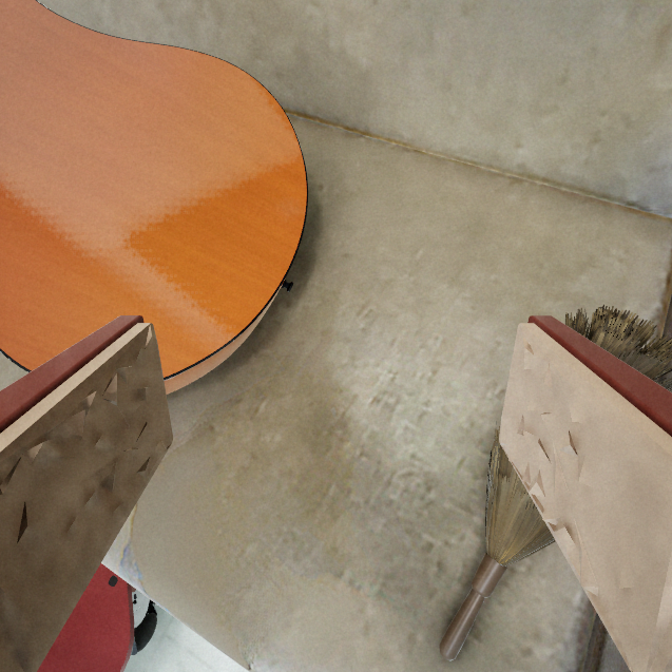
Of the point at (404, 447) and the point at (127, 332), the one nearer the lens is the point at (127, 332).
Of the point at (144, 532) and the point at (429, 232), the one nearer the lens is the point at (144, 532).
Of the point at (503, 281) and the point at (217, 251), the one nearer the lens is the point at (217, 251).
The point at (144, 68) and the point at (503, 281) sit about 431 mm from each other.
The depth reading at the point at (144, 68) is 415 mm.
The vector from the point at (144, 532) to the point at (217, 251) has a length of 285 mm.
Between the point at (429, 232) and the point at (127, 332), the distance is 498 mm.
